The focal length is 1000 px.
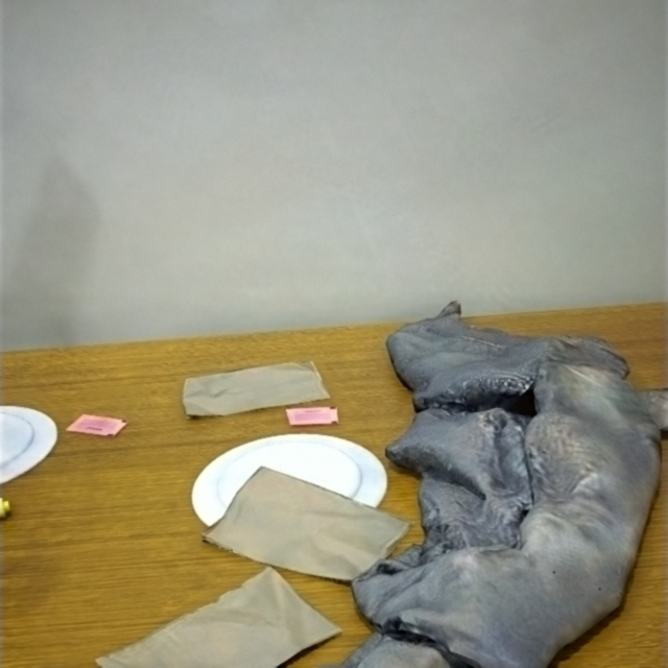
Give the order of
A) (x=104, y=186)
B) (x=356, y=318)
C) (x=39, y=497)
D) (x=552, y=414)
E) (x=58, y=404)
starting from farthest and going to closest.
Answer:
(x=356, y=318)
(x=104, y=186)
(x=58, y=404)
(x=39, y=497)
(x=552, y=414)

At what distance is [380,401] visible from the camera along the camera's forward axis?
1.111 metres

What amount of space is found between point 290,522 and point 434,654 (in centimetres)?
24.9

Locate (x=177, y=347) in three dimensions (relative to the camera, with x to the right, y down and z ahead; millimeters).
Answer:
(-200, 17, 1279)

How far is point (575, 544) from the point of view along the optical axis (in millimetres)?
773

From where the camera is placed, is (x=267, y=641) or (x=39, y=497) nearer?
(x=267, y=641)

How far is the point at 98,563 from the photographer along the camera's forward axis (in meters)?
0.877

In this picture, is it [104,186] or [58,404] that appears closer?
[58,404]

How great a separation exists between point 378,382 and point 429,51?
0.400 metres

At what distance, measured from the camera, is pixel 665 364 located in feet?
3.751

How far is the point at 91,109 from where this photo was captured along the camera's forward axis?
3.955 feet

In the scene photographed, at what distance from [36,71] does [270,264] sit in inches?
14.47

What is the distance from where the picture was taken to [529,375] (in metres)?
0.957

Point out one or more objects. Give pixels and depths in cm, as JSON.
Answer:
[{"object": "pink packet", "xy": [299, 419], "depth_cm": 107.9}, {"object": "gray cloth", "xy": [525, 402], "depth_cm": 102.2}, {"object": "brown napkin", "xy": [337, 538], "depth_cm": 87.7}]

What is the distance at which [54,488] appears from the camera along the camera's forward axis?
39.05 inches

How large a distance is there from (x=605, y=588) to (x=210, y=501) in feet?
1.233

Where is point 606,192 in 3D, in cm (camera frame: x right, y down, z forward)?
(34.7, -18.0, 126.7)

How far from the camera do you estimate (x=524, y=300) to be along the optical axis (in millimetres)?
1324
